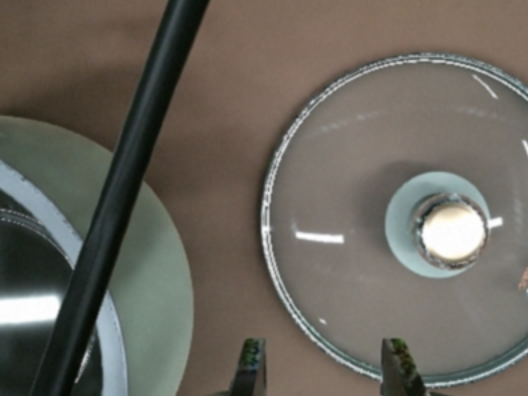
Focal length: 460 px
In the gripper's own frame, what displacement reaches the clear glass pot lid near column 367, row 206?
Right by 3.6 centimeters; up by 2.1 centimeters; forward by 16.3 centimeters.
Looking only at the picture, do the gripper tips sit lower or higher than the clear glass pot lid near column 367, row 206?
Lower.
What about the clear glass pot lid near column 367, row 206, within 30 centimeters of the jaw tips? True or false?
True.
